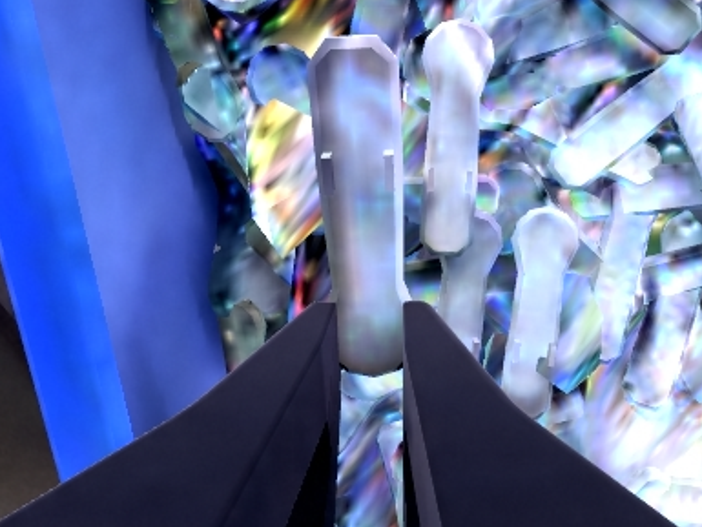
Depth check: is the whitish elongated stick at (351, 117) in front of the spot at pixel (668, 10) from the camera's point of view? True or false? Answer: true
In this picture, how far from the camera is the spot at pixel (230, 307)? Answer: 5.6 inches
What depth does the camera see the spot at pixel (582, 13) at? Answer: 5.0 inches
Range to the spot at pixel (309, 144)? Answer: 4.9 inches
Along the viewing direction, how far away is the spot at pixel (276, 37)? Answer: 5.0 inches
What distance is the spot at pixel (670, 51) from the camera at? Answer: 4.8 inches
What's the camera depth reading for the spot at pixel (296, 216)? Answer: 4.8 inches
